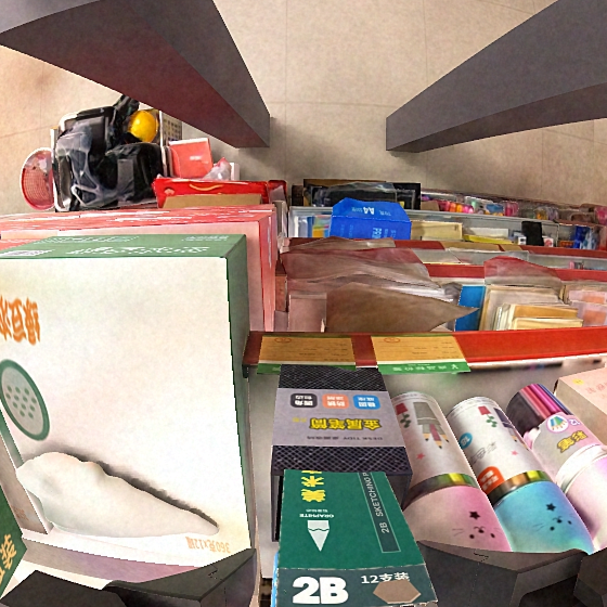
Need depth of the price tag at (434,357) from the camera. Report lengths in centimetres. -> About 28.1 cm.
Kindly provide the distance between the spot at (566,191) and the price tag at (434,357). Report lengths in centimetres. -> About 180.3 cm.
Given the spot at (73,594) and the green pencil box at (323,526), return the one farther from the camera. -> The green pencil box at (323,526).
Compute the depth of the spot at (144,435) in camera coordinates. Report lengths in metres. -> About 0.234 m.
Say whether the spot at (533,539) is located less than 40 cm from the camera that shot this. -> Yes.
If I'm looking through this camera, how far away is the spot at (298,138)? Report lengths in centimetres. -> About 146.1 cm.
